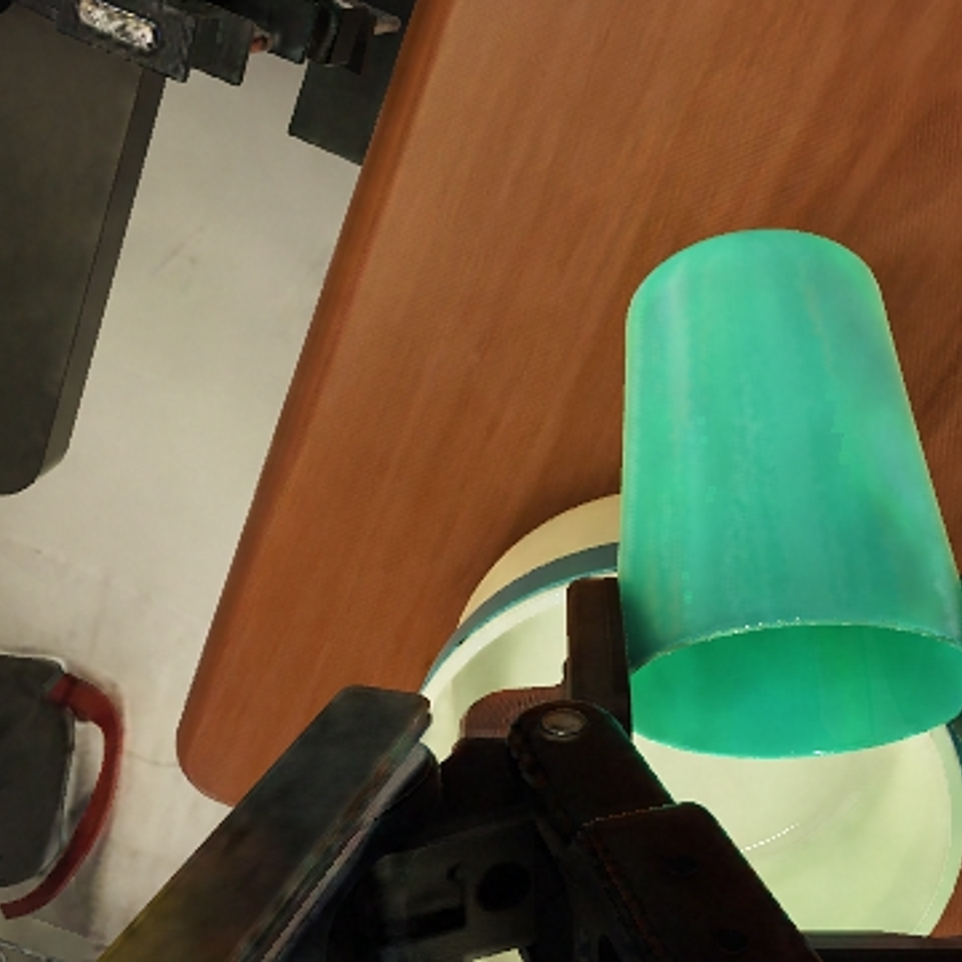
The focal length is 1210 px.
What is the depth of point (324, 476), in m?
0.310
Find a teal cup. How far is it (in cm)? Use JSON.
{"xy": [845, 583], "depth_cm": 14.1}
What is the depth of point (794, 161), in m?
0.270
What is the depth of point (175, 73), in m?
0.280
